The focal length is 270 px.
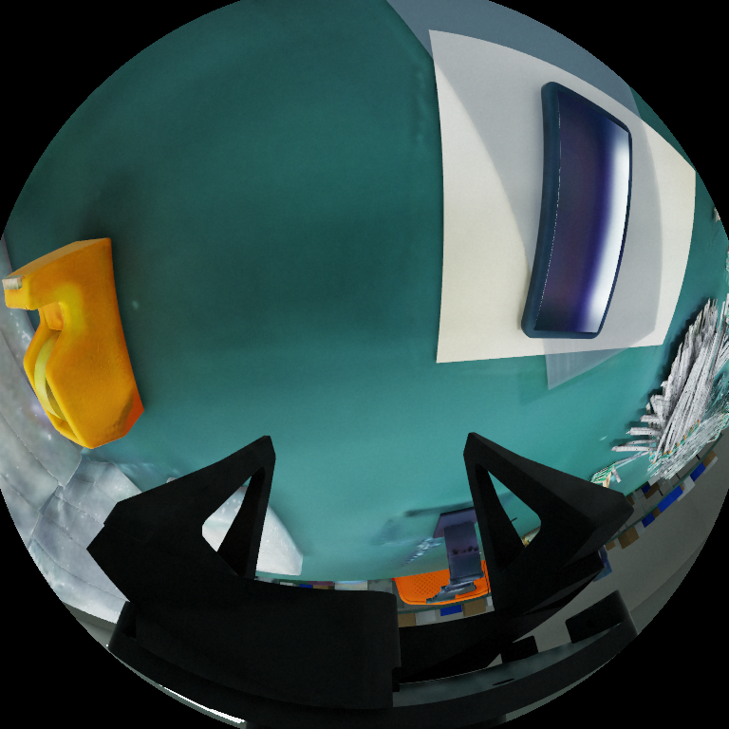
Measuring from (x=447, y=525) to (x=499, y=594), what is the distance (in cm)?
31.4

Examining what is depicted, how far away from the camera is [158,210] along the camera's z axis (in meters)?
0.104

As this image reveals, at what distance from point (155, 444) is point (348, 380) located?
0.241 metres

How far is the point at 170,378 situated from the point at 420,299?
0.637ft

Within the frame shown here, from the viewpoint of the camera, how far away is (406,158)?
10.2 centimetres

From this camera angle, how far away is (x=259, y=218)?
11.7cm

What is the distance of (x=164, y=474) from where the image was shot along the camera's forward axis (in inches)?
10.14

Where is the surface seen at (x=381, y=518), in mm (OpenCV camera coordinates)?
(22, 205, 311)

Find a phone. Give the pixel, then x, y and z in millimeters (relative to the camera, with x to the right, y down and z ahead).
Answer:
(585, 242), at (134, -74, 110)

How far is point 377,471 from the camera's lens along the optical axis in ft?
0.792

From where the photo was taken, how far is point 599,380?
19.1cm

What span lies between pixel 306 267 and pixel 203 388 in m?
0.125

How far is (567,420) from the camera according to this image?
221 mm

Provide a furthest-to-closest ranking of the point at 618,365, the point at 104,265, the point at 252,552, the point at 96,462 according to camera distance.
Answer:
the point at 96,462
the point at 618,365
the point at 104,265
the point at 252,552

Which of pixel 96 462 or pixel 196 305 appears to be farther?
pixel 96 462

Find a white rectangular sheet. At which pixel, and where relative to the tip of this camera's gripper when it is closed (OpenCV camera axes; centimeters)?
(477, 280), offset (6.3, -8.6, 2.4)

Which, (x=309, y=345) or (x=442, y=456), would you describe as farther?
(x=442, y=456)

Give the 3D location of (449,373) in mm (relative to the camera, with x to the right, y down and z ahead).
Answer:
(59, 6, 178)

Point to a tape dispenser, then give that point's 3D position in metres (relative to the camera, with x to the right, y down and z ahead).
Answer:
(85, 346), at (-0.180, -0.011, 0.103)

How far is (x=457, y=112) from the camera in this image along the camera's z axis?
0.084 metres
